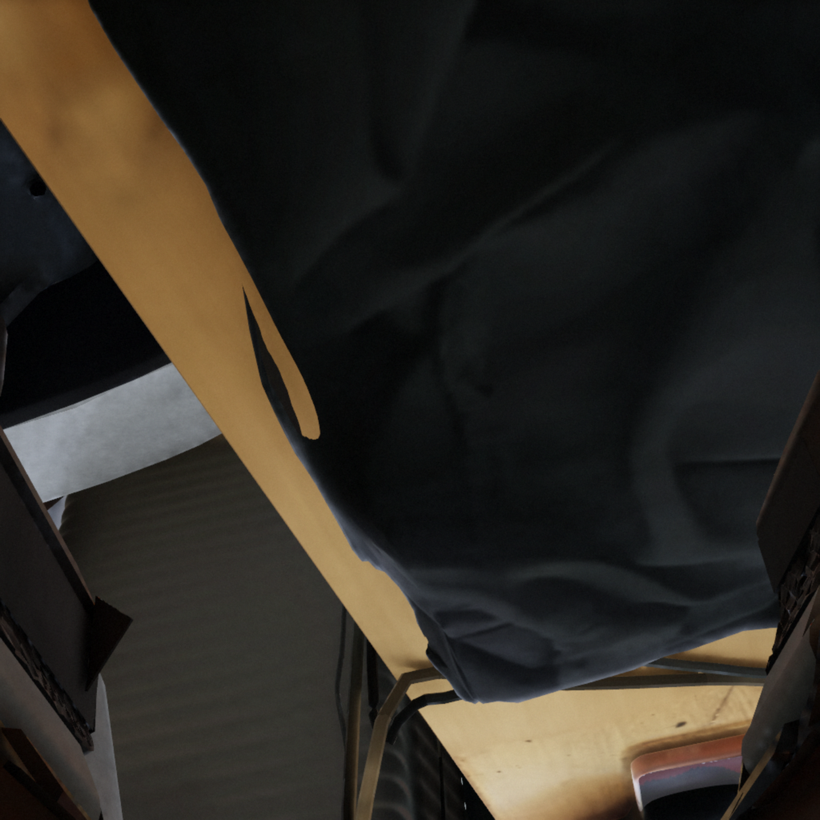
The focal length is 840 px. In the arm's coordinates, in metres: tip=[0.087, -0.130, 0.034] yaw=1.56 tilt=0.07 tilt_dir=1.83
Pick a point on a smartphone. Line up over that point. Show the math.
Smartphone: at (651, 772)
Going straight down, the gripper lands at: (387, 173)
Offset right in the picture ≈ 0.134 m
Offset up in the picture ≈ -0.418 m
Picture right, in the arm's axes = (cos(yaw), sin(yaw)) = (cos(1.56), sin(1.56)) = (0.011, 1.000)
Picture up, in the arm's axes = (-sin(yaw), cos(yaw)) = (-1.000, 0.011)
Move = offset right · picture right + offset up · picture up = 0.134 · (0.011, 1.000) + (-0.418) · (-1.000, 0.011) = (0.419, 0.129) m
Goal = tip + move = (0.087, -0.130) + (0.419, 0.129) = (0.506, -0.001) m
Distance to move = √(0.419² + 0.129²) = 0.438 m
Lined up to begin with (within 0.02 m)? 0.438 ≥ 0.02, so no
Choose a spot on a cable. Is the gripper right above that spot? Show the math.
Cable: at (351, 810)
Going straight down, the gripper lands at: (387, 173)
Offset right in the picture ≈ -0.035 m
Offset up in the picture ≈ -0.298 m
Picture right, in the arm's axes = (cos(yaw), sin(yaw)) = (cos(1.56), sin(1.56)) = (0.011, 1.000)
Picture up, in the arm's axes = (-sin(yaw), cos(yaw)) = (-1.000, 0.011)
Move = offset right · picture right + offset up · picture up = -0.035 · (0.011, 1.000) + (-0.298) · (-1.000, 0.011) = (0.298, -0.038) m
Goal = tip + move = (0.087, -0.130) + (0.298, -0.038) = (0.385, -0.168) m
Distance to move = √(0.298² + (-0.038)²) = 0.300 m
Lined up (within 0.02 m)? 0.300 ≥ 0.02, so no
